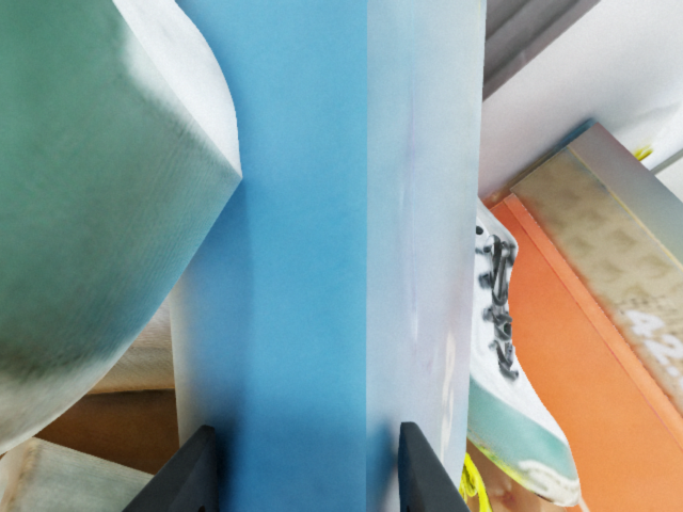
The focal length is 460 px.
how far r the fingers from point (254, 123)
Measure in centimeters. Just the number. 6.6
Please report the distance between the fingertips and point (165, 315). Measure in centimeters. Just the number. 5.3
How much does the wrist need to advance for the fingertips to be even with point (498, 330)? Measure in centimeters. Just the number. 21.0
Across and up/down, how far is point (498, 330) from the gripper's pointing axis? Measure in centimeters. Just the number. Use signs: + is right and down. (12.3, 14.2)
